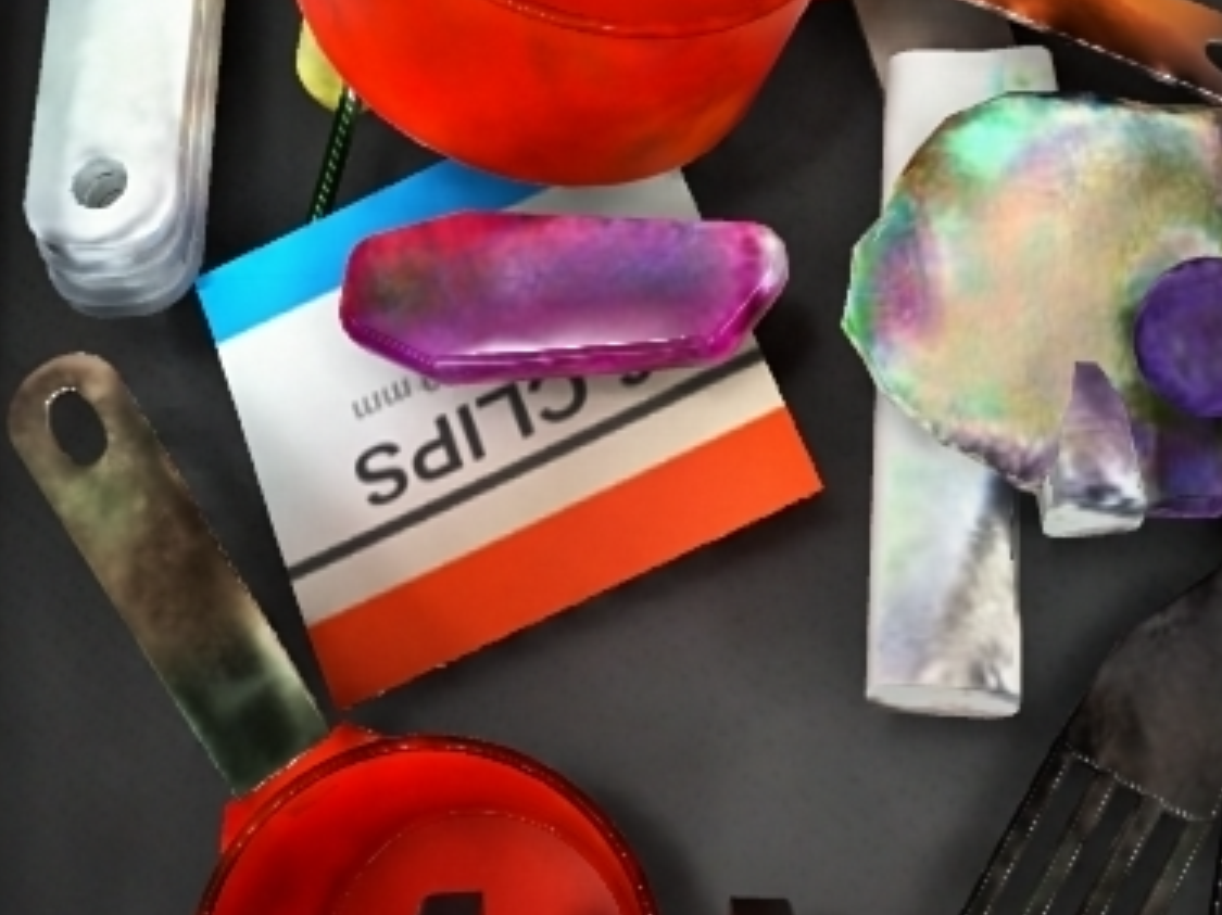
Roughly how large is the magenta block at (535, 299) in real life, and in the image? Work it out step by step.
Actual size ≈ 5.7 cm
Endpoints: (338, 299), (774, 299)
Size in the image = 774 - 338 = 436 px
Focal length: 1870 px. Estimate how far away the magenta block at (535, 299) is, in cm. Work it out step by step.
Depth = focal length × actual size / size in the image = 1870 × 5.7 / 436 = 24.4 cm
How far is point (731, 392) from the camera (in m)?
0.254
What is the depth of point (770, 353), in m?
0.272
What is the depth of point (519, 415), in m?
0.258
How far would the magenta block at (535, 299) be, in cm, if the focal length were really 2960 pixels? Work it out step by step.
Depth = focal length × actual size / size in the image = 2960 × 5.7 / 436 = 38.7 cm
